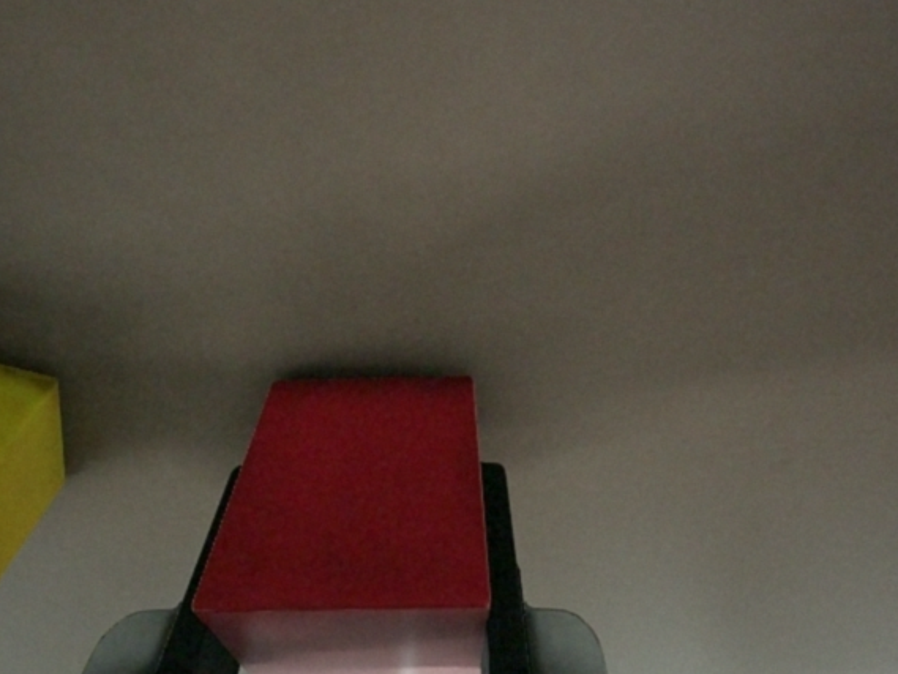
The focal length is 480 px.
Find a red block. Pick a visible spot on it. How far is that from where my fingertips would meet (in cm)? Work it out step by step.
Where the fingertips would meet: at (374, 474), depth: about 11.3 cm
Red block: at (354, 570), depth: about 8.0 cm
Forward = object depth - fingertip depth = 8.0 - 11.3 = -3.3 cm
Right of the fingertips: about 0.1 cm
Down from the fingertips: about 0.3 cm
Total distance = sqrt(forward^2 + right^2 + down^2) = sqrt((-3.3)^2 + 0.1^2 + 0.3^2) = 3.3 cm
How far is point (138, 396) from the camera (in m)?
0.119
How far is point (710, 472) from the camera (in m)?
0.139
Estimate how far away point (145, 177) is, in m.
0.083
